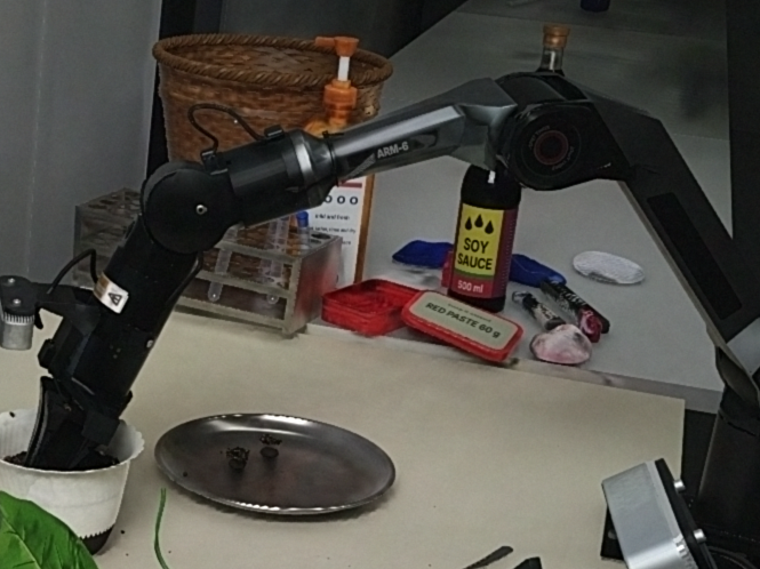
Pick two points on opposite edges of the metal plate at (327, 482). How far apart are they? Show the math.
True size ~ 20.1 cm
Opposite edges: (154, 452), (395, 474)
Apparent size = sqrt((395 - 154)**2 + (474 - 452)**2) = 242 px
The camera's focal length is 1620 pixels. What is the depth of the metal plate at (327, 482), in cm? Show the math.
Depth = focal length * true size / apparent size = 1620 * 20.1 / 242 = 134.6 cm
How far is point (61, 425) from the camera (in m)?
1.17
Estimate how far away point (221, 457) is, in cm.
139.0
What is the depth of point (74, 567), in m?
0.98
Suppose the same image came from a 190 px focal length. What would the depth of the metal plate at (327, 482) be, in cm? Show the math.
Depth = focal length * true size / apparent size = 190 * 20.1 / 242 = 15.8 cm
